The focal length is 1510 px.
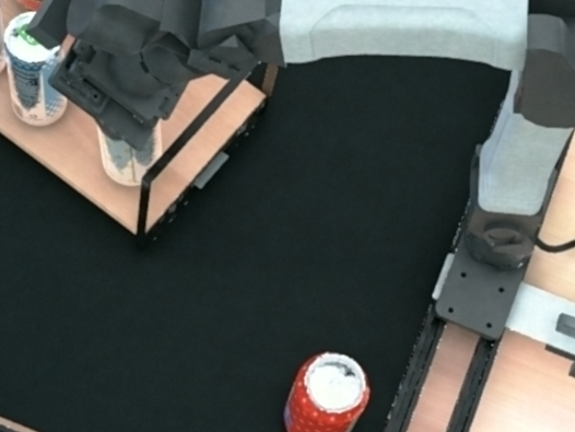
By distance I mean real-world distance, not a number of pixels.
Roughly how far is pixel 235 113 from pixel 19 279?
0.884 feet

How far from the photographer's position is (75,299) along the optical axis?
4.813 feet

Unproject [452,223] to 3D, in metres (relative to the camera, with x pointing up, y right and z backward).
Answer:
(-0.008, 0.168, -1.540)

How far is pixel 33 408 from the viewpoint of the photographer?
1422 millimetres

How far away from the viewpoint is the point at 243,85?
1.527 m

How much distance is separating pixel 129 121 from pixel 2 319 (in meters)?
0.284

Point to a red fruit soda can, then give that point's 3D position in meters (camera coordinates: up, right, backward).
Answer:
(319, 423), at (-0.184, 0.029, -1.342)

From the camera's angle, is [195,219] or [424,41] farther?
[195,219]

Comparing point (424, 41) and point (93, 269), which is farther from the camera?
point (93, 269)

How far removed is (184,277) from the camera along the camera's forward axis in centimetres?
148.7

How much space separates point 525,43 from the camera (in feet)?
3.567

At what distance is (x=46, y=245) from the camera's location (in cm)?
148.5

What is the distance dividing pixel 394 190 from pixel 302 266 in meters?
0.128

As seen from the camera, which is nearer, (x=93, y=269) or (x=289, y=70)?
(x=93, y=269)

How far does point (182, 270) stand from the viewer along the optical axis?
1.490 metres

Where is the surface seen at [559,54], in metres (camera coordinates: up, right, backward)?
(0.115, 0.193, -1.074)

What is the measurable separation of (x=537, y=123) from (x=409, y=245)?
373 mm

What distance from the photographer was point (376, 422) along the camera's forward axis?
145.2cm
